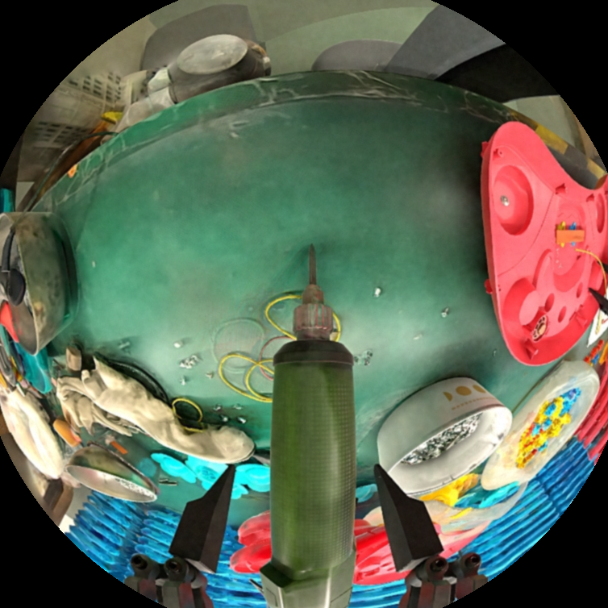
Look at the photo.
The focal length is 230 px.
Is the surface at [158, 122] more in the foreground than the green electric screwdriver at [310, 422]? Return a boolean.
False
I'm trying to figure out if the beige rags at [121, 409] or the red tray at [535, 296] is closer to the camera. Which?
The red tray
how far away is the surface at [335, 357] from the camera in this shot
Approx. 0.094 metres
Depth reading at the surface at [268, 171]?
Approx. 0.126 metres
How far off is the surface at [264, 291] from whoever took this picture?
Approx. 0.153 metres
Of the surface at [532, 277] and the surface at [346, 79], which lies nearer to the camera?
The surface at [346, 79]
